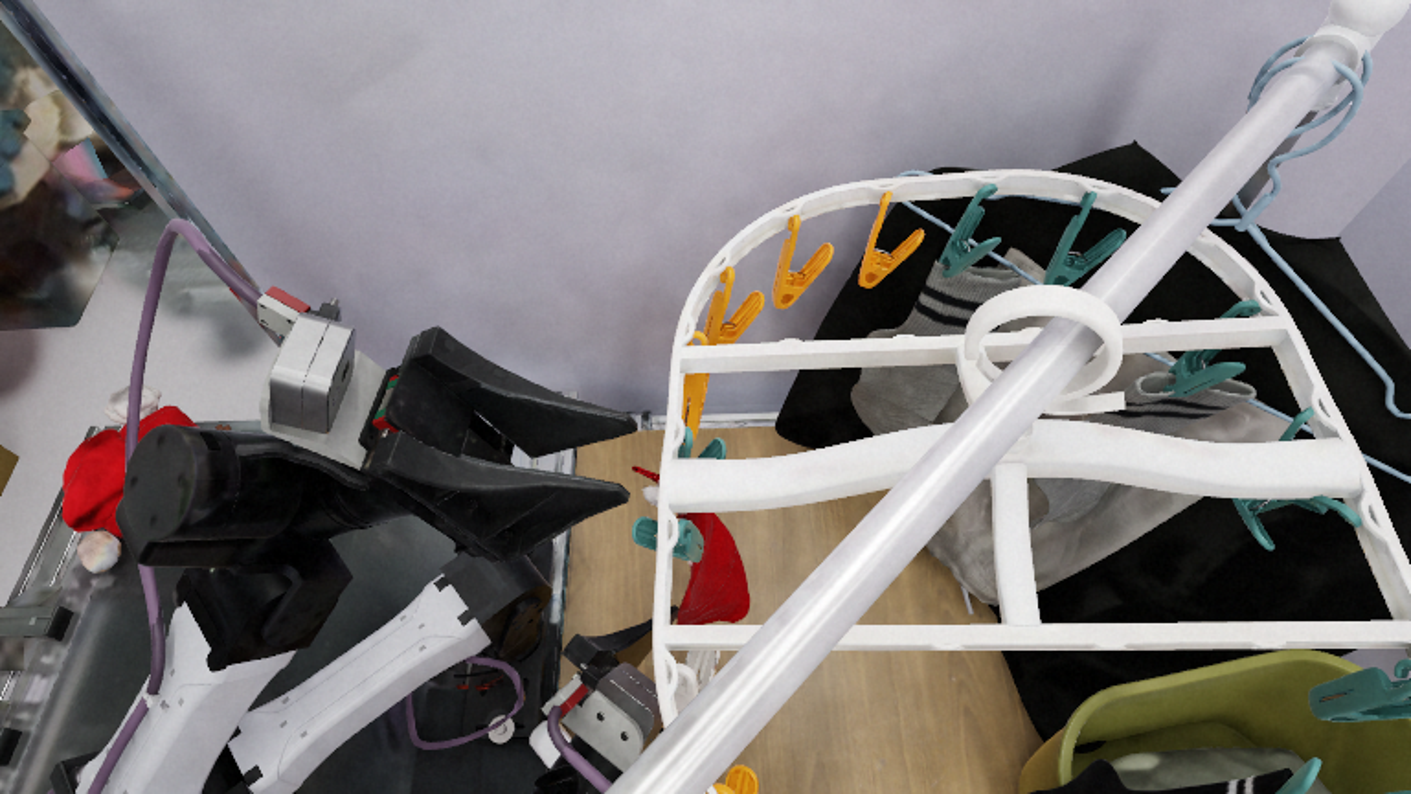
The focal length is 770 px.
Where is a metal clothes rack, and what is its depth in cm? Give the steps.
Location: (833, 592)
Edges: (835, 549), (881, 592)
Span in pixels = sqrt((881 - 835)^2 + (592 - 549)^2) = 63 px
Real span ≈ 1.9 cm
Depth = focal length * real span / span in pixels = 770 * 1.9 / 63 = 23.2 cm
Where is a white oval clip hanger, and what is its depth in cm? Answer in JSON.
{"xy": [1108, 445], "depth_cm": 34.0}
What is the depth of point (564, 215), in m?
0.702
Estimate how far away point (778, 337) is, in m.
0.857
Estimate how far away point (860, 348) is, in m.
0.416
